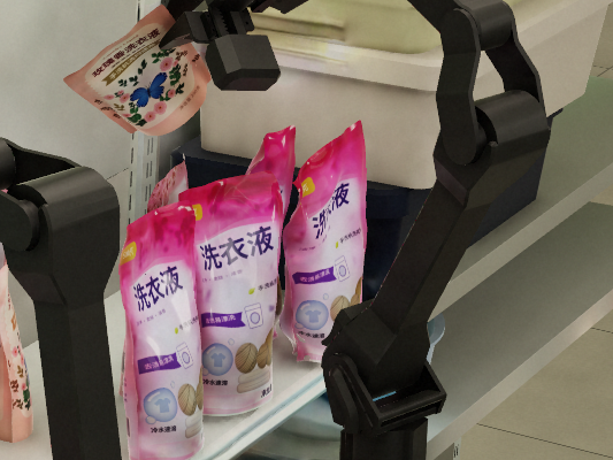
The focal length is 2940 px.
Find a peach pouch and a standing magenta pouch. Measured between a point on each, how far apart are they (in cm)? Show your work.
Peach pouch: pixel (135, 94), depth ~ 260.9 cm
Standing magenta pouch: pixel (335, 222), depth ~ 278.1 cm
Gap across the image ~ 22.3 cm
Depth gap = 278.1 - 260.9 = 17.2 cm
Straight-line distance = sqrt(gap across the image**2 + depth gap**2) = sqrt(22.3**2 + 17.2**2) = 28.2 cm
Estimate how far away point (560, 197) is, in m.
3.257
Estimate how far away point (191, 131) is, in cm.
306.1
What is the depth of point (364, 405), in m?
2.452
